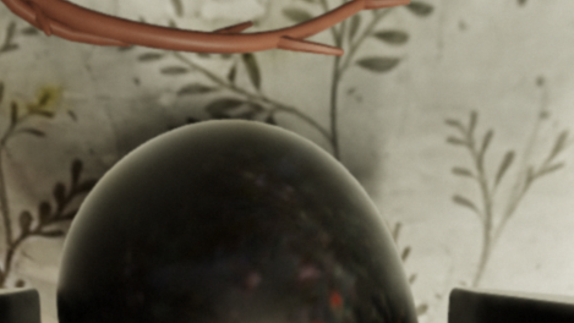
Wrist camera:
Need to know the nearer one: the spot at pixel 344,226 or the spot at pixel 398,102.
Of the two, the spot at pixel 344,226 and the spot at pixel 398,102, the one nearest the camera is the spot at pixel 344,226.
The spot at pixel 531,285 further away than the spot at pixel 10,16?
Yes.
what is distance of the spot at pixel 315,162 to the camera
The spot at pixel 315,162 has a depth from the camera of 10.7 cm.
